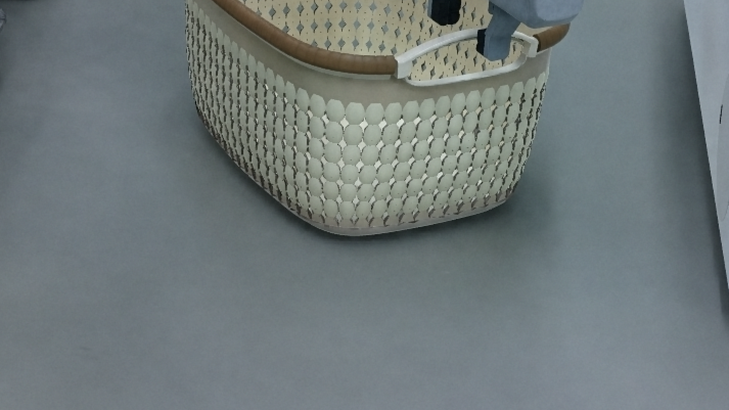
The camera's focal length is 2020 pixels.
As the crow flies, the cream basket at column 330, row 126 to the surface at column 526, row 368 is 0.2 metres.
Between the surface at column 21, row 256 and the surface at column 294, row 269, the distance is 0.2 metres.
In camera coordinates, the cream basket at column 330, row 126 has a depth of 1.4 metres.
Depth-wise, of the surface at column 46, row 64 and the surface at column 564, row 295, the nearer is the surface at column 564, row 295.
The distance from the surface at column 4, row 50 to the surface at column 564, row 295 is 0.6 metres.
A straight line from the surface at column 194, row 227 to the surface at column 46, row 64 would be 0.3 metres long.
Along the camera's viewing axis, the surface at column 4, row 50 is 1.7 metres out.
